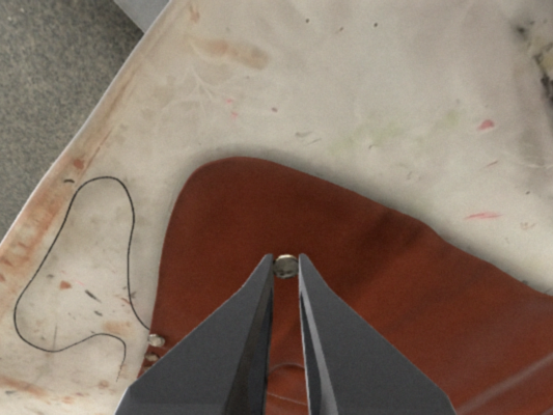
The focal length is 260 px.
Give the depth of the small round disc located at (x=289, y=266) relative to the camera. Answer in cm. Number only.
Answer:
11.3
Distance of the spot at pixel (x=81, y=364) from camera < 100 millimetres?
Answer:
no
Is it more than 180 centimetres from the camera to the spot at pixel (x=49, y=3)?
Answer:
no
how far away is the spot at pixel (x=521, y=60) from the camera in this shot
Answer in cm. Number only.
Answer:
11.3
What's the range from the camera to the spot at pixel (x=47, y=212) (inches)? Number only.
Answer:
6.4
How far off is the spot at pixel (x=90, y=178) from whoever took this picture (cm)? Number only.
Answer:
15.1
